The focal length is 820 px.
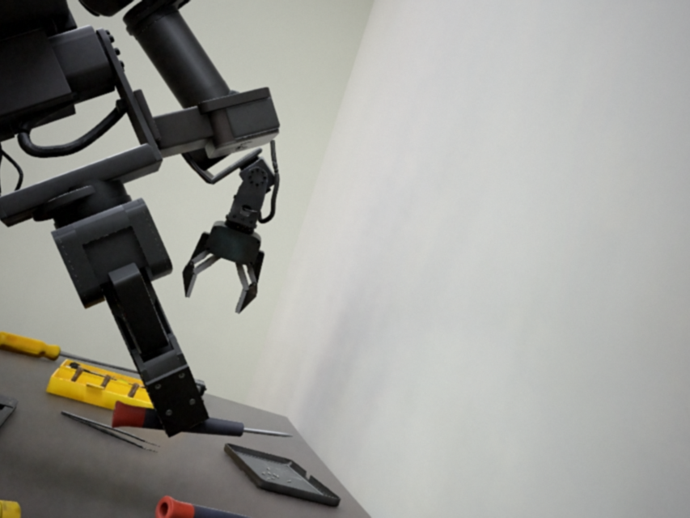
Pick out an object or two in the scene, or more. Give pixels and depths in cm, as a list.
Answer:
- black phone back cover (288,471): 81.4 cm
- black tweezers (82,421): 74.0 cm
- large yellow screwdriver (40,349): 115.2 cm

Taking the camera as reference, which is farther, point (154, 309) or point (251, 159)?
point (251, 159)

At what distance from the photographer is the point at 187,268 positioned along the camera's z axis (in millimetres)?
1273

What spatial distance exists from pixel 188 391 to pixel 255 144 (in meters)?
0.163

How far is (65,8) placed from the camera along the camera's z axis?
483 millimetres

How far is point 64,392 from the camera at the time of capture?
863 millimetres

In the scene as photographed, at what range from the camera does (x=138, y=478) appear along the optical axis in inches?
22.97

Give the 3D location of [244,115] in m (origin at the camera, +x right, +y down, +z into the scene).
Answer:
(-0.062, -0.088, 0.506)

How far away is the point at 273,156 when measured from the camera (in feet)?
4.007

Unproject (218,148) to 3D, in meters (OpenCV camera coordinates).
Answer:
(-0.077, -0.068, 0.506)

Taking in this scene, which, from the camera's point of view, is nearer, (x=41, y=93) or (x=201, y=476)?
(x=41, y=93)

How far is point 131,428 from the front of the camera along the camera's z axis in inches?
31.33

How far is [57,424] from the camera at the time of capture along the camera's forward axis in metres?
0.699

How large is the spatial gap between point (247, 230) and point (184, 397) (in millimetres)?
791

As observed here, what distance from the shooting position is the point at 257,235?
4.259 ft

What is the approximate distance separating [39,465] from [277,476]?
268 millimetres

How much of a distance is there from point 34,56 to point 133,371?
0.860 metres

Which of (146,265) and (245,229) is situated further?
(245,229)
